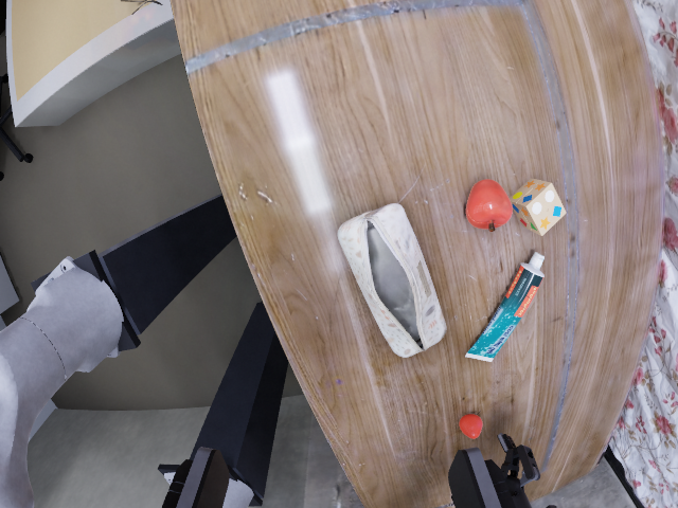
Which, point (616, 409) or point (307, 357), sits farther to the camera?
point (616, 409)

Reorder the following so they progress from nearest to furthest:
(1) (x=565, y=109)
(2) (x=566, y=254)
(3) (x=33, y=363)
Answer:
(3) (x=33, y=363) → (1) (x=565, y=109) → (2) (x=566, y=254)

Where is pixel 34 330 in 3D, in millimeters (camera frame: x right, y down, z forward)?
(-378, 95, 263)

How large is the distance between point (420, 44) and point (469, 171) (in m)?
0.17

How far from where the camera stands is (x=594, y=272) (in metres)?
0.42

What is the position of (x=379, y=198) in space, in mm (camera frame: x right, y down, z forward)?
(49, -67, 379)

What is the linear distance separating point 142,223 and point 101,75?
68.2 centimetres

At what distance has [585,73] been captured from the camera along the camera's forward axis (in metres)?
0.32

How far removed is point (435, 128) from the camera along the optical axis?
0.35 meters

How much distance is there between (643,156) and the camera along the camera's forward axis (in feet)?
1.15

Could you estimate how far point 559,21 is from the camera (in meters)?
0.29

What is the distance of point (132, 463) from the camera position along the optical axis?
119.5 cm

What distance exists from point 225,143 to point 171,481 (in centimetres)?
76.5

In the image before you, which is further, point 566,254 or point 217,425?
point 217,425

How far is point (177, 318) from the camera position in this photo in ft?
4.64

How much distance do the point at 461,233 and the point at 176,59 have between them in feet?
4.28

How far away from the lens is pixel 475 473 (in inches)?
3.20
